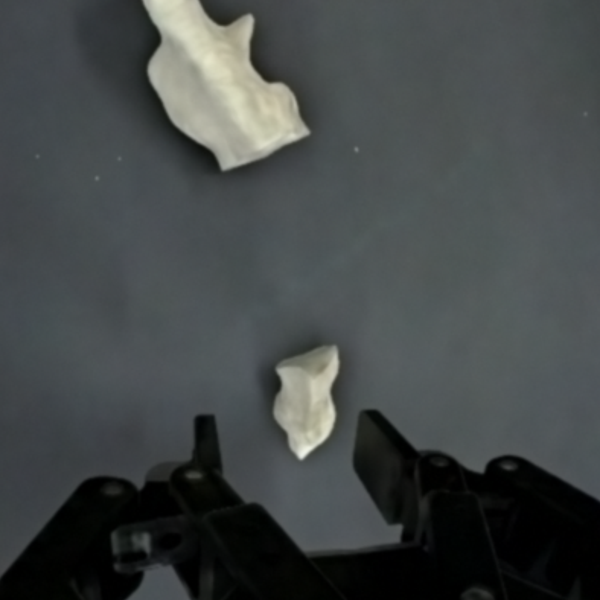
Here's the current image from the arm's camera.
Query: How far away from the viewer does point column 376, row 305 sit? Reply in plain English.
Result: Point column 376, row 305 sits about 20.6 centimetres away.
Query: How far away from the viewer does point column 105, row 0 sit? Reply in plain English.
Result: Point column 105, row 0 sits about 16.3 centimetres away.
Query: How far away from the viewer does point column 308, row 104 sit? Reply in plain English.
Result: Point column 308, row 104 sits about 18.6 centimetres away.
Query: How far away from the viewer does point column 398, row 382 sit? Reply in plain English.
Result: Point column 398, row 382 sits about 21.4 centimetres away.
